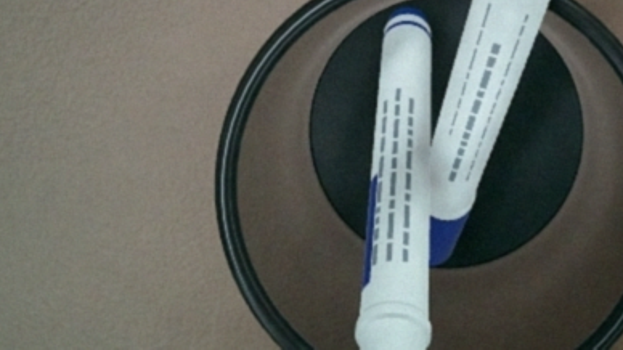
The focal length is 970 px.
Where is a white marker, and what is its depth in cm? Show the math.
Pixel: (400, 108)
Edge pixels: (370, 178), (429, 179)
Apparent size = sqrt((429 - 370)^2 + (179 - 178)^2) = 59 px
Physical size ≈ 1.4 cm
Distance from the camera = focal length * physical size / apparent size = 970 * 1.4 / 59 = 23.0 cm
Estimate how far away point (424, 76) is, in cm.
25.3
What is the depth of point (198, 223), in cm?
28.9
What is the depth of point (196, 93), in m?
0.288
